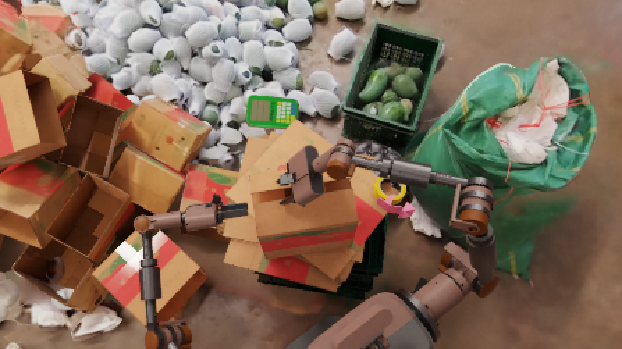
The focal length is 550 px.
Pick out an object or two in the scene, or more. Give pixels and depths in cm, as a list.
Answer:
- tilted carton (11, 135): 197.9 cm
- green plastic crate (430, 43): 280.2 cm

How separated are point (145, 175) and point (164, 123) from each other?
0.26 metres

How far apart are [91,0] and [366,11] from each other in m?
1.51

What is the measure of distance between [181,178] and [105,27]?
35.87 inches

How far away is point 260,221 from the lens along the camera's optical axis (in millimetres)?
1599

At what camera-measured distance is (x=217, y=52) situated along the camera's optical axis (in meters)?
2.73

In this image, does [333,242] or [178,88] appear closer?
[333,242]

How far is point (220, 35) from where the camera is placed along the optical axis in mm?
2883

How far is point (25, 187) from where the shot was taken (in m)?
2.26

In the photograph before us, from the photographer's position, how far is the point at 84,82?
2.43 m

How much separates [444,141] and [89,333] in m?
1.78

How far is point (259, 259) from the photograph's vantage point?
74.94 inches

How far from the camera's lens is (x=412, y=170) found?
4.276ft

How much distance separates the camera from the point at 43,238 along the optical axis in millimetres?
2257

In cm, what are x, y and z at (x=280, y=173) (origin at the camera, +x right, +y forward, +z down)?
(-9.3, 166.5, -0.4)

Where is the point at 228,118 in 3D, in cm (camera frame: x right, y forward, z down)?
(-43.1, 286.7, -29.2)

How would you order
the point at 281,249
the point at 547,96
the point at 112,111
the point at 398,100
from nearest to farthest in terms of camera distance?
the point at 281,249 → the point at 547,96 → the point at 112,111 → the point at 398,100

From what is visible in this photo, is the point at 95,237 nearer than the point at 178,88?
Yes
